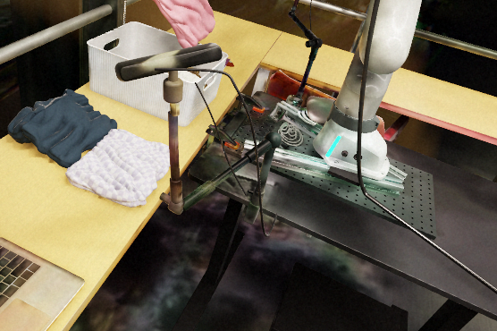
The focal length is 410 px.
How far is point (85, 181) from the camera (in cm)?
97.7
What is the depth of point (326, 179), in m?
1.162
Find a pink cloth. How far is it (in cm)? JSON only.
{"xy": [196, 26], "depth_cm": 122.9}
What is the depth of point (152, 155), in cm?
109.7
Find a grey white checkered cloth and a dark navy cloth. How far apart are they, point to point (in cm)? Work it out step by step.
Grey white checkered cloth: pixel (120, 174), depth ≈ 99.4 cm
Dark navy cloth: pixel (63, 143), depth ≈ 104.5 cm
Offset in the image plane ≈ 17.5 cm
Depth offset = 104.5 − 99.4 = 5.1 cm
Distance = √(offset in the image plane² + depth offset²) = √(17.5² + 5.1²) = 18.2 cm
